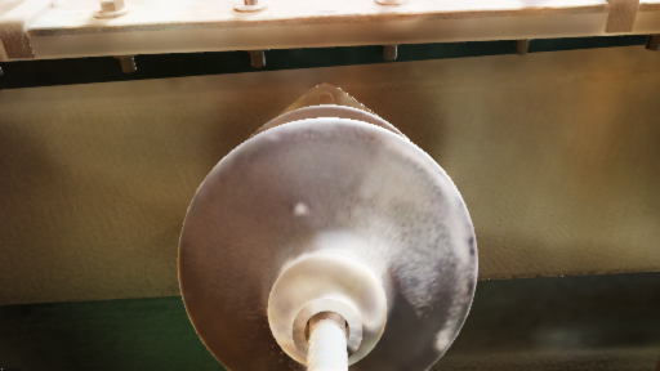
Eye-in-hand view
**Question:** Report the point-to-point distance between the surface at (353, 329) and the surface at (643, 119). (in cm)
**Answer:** approx. 34.8 centimeters

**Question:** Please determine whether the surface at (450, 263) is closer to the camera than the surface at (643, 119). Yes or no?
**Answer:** yes

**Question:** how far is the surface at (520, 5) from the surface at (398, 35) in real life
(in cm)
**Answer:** approx. 7.9 centimeters

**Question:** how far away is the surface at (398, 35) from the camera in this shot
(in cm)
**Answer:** approx. 37.9 centimeters

